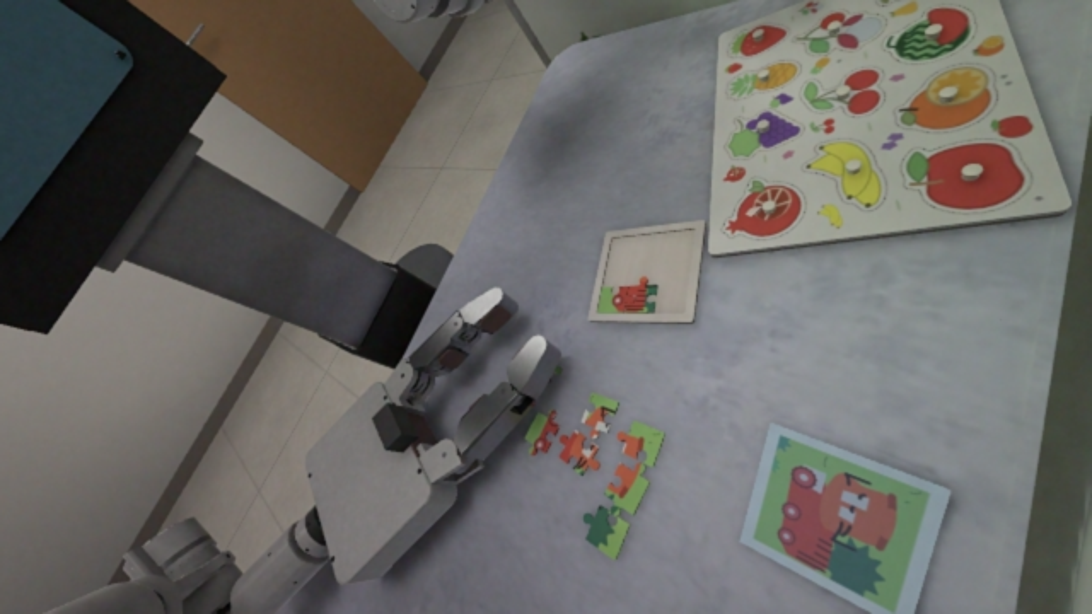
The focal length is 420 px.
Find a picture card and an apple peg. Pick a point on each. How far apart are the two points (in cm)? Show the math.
Picture card: pixel (847, 503), depth ~ 27.3 cm
Apple peg: pixel (940, 185), depth ~ 31.2 cm
Difference across the image ~ 23.8 cm
Depth difference = 31.2 - 27.3 = 3.9 cm
Distance = sqrt(difference across the image**2 + depth difference**2) = sqrt(23.8**2 + 3.9**2) = 24.1 cm
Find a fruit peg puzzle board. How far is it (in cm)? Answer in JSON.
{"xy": [1050, 185], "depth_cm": 27.8}
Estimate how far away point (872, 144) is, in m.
0.351
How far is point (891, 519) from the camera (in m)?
0.258
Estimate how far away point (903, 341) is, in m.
0.292
